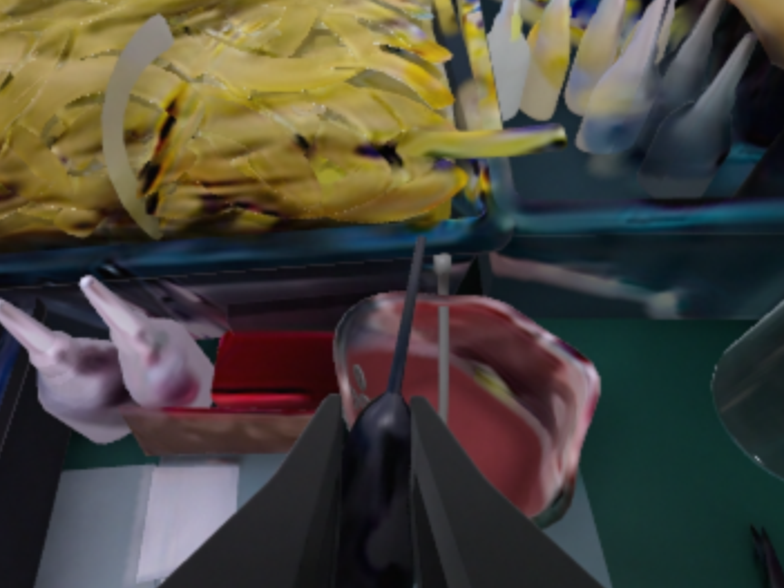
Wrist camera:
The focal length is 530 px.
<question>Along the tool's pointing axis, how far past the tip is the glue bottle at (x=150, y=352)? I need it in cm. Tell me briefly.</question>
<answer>Approx. 7.6 cm.</answer>
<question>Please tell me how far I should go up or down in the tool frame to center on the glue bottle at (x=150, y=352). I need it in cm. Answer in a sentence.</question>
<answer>Move 4.2 cm down.</answer>
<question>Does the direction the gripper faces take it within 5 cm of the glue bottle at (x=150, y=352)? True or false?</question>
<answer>false</answer>
